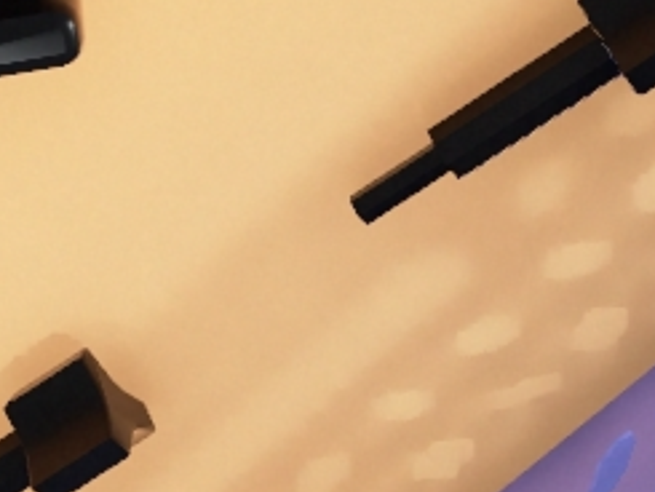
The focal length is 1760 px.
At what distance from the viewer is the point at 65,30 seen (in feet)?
0.543

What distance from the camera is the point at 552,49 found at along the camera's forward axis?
195mm

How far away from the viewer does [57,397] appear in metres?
0.207

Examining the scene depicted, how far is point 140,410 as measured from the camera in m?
0.213

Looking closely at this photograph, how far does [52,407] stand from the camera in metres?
0.208

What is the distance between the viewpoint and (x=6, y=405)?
209 millimetres

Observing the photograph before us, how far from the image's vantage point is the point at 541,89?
0.194 meters

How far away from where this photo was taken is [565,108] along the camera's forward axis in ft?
0.640

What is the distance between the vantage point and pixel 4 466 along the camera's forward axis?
0.210 metres
